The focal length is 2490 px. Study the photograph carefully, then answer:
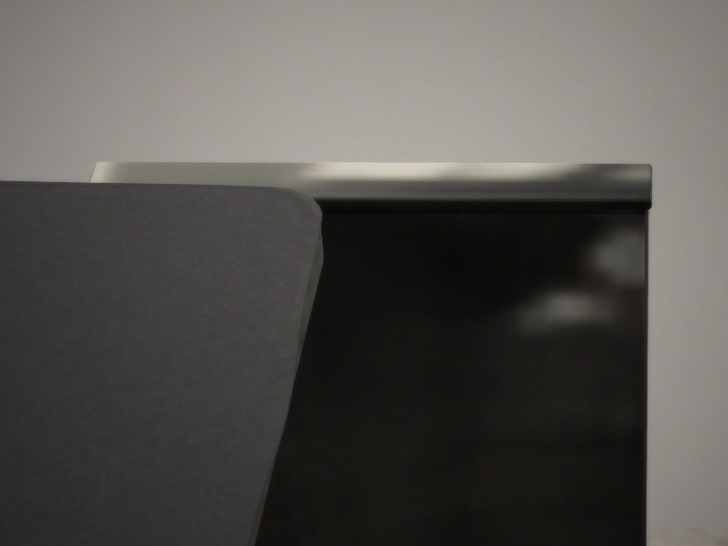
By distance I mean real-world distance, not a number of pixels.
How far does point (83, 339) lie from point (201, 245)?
0.09m

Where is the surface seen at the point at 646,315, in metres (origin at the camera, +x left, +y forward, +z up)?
(-0.185, 1.641, -0.028)

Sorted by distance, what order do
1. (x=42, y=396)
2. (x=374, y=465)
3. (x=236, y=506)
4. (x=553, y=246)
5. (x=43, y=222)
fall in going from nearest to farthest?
(x=236, y=506) < (x=42, y=396) < (x=43, y=222) < (x=553, y=246) < (x=374, y=465)

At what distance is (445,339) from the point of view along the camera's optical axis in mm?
1664

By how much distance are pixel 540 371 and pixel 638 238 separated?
12.5 centimetres

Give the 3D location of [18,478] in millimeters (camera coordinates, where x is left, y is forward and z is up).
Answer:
(144, 1039, -85)

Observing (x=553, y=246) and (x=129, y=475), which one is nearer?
(x=129, y=475)

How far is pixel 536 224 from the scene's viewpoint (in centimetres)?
160.4

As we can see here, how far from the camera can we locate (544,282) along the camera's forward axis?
1.63 metres

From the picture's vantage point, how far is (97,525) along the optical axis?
1.01m

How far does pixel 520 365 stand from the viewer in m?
1.67

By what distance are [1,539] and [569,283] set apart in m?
0.69

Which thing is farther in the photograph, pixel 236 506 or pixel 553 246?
pixel 553 246

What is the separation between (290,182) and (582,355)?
8.94 inches

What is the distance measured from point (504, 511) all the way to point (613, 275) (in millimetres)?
215

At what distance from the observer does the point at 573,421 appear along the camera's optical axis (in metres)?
1.69

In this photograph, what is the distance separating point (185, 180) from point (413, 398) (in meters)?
0.22

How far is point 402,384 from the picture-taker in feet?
5.54

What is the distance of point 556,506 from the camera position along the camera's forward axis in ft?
5.69

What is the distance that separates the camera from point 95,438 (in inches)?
41.66

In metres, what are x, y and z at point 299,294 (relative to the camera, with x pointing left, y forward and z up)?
(0.030, 1.139, -0.010)

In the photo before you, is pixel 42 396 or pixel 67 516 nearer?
pixel 67 516

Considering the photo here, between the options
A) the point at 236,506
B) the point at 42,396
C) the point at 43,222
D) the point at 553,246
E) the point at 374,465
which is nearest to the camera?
the point at 236,506
